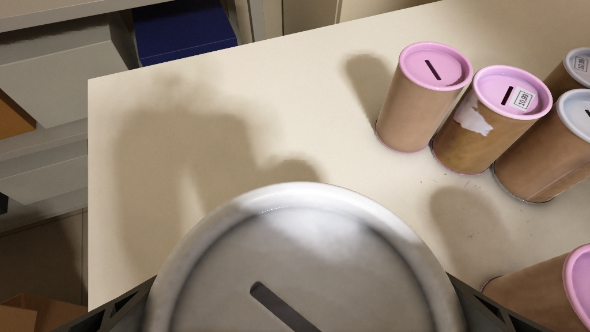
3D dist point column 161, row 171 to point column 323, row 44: 32 centimetres
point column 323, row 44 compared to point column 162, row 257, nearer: Point column 162, row 257
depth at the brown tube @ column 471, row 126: 30 centimetres
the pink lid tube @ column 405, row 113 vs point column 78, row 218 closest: The pink lid tube @ column 405, row 113
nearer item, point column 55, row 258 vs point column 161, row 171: Point column 161, row 171
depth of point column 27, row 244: 108 centimetres
